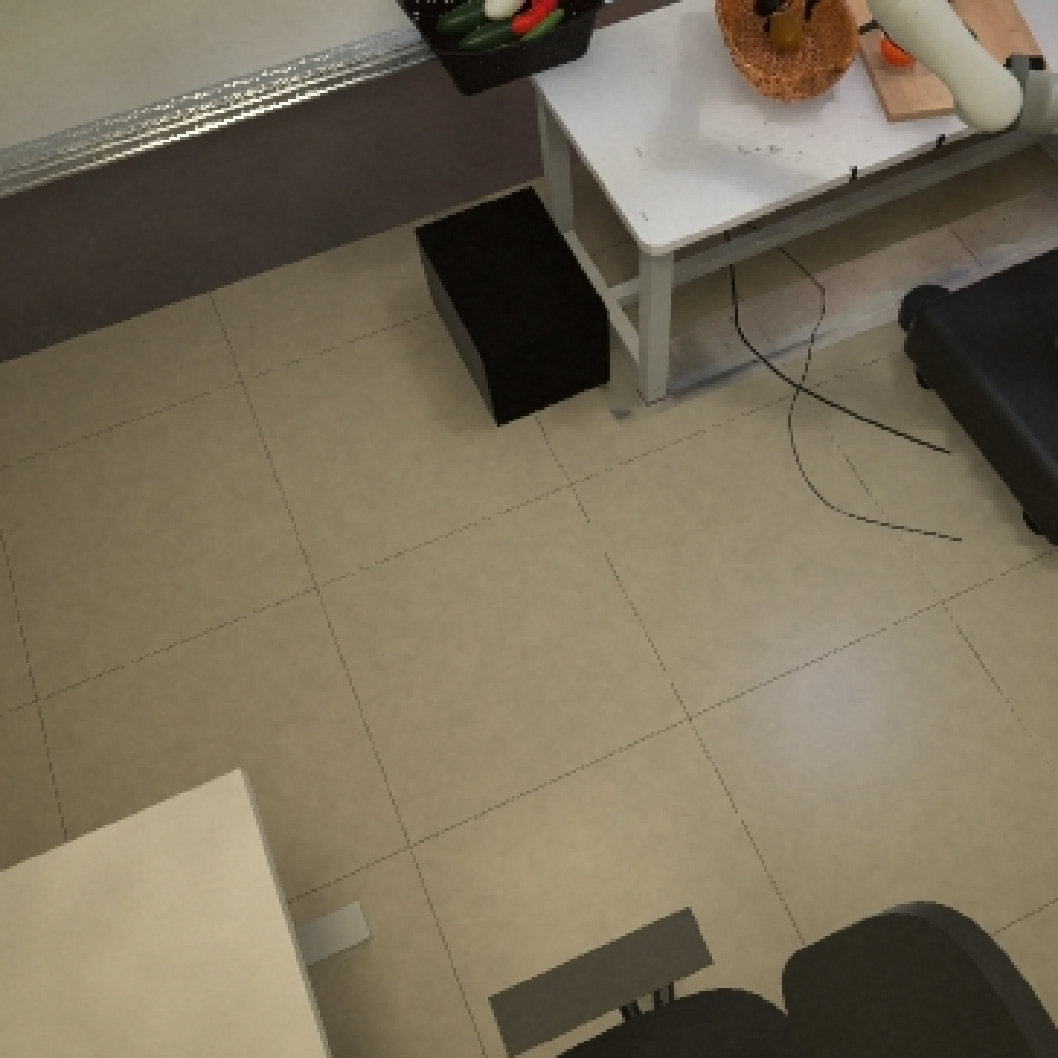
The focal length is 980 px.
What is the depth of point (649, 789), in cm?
194.1
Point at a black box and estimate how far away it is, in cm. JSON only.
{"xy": [495, 263], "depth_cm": 219.3}
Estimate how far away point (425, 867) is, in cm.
188.2
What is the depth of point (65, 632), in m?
2.102
